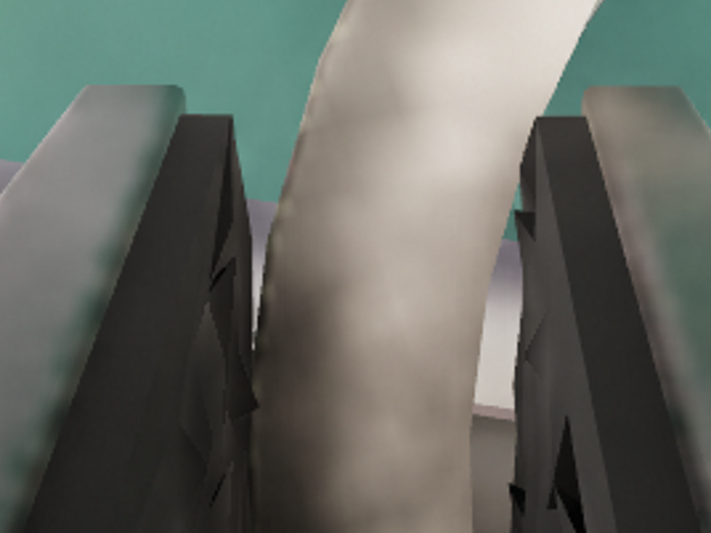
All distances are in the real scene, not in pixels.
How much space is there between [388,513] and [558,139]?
0.016m

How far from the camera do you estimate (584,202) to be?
0.064 meters

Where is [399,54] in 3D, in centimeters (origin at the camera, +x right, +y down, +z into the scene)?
(0.2, -0.8, 7.6)

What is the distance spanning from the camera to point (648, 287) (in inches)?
2.17

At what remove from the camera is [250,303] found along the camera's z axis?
7.5 centimetres

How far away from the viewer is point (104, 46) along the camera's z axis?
12.8cm

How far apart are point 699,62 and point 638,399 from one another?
0.263ft

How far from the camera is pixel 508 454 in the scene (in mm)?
296

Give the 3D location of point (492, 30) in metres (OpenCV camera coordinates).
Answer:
(0.005, -0.009, 0.075)

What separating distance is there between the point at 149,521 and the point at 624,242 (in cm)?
2.0

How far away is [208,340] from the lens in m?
0.061

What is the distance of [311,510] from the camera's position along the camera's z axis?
0.246 feet

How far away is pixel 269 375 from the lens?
0.075 metres

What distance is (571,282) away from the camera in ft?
0.188

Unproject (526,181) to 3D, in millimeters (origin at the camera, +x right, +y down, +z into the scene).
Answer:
(7, -3, 72)
